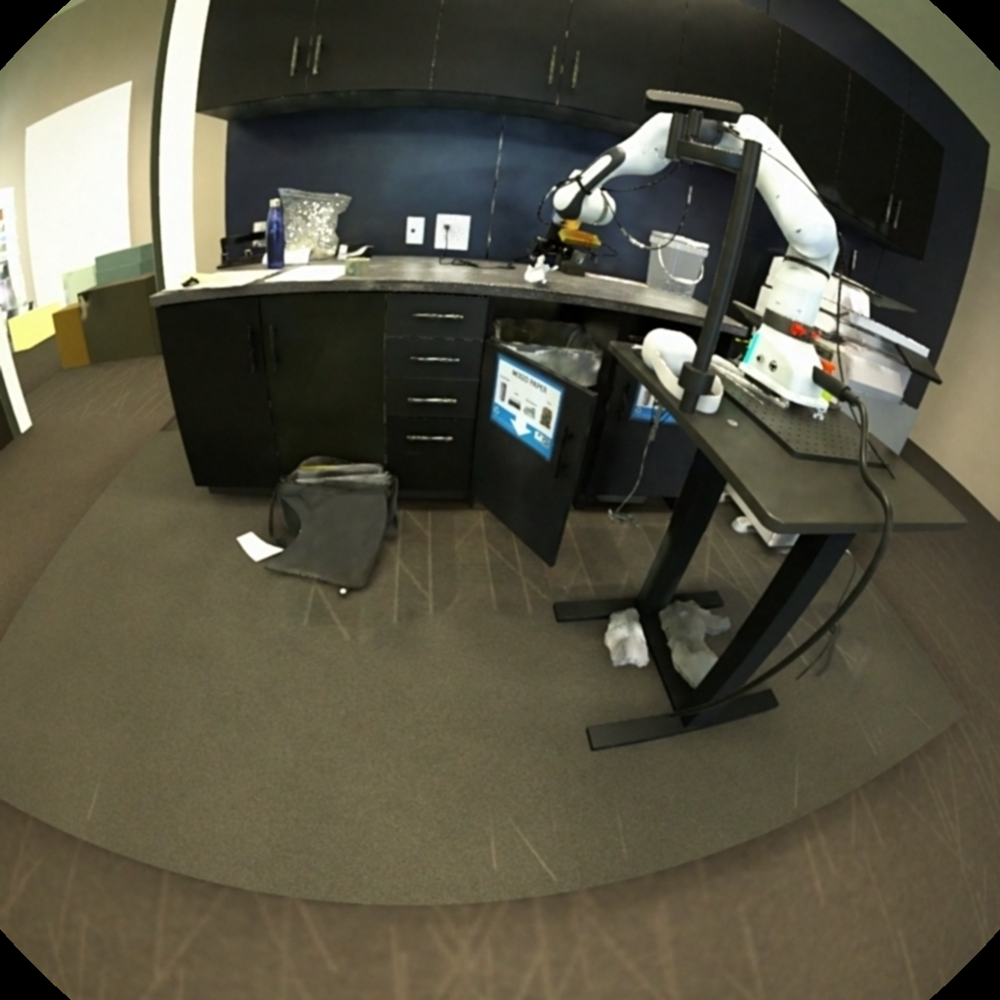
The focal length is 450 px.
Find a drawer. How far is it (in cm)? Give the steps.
Location: (396, 397)
Endpoints: (384, 396), (477, 399)
Size in pixels = √((477 - 384)² + (399 - 396)²) = 93 px
True size ≈ 30.6 cm
Depth = focal length · true size / size in pixels = 450 · 30.6 / 93 = 148.1 cm
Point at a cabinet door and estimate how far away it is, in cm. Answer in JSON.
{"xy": [321, 342], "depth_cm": 128.5}
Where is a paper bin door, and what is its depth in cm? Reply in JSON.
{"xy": [557, 412], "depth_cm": 119.3}
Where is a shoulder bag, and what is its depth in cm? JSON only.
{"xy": [330, 525], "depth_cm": 141.3}
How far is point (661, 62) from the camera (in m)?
1.005
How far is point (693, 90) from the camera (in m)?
1.071
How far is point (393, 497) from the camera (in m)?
1.551
